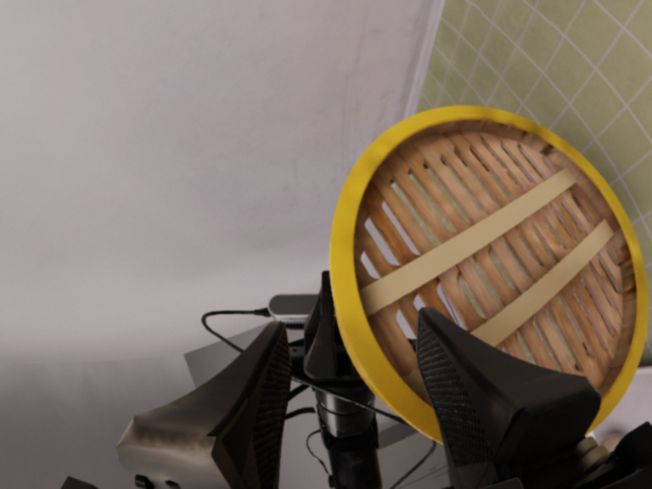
| the bamboo steamer basket at x=612, y=277 depth (from camera) | 16.8 centimeters |
| the spot at pixel x=462, y=78 vs the spot at pixel x=474, y=396 nearer | the spot at pixel x=474, y=396 |
| range to the spot at pixel x=563, y=321 | 15.8 centimeters |
| the spot at pixel x=175, y=476 camera distance | 4.5 centimeters |
| the spot at pixel x=621, y=96 depth estimate | 15.2 centimeters |
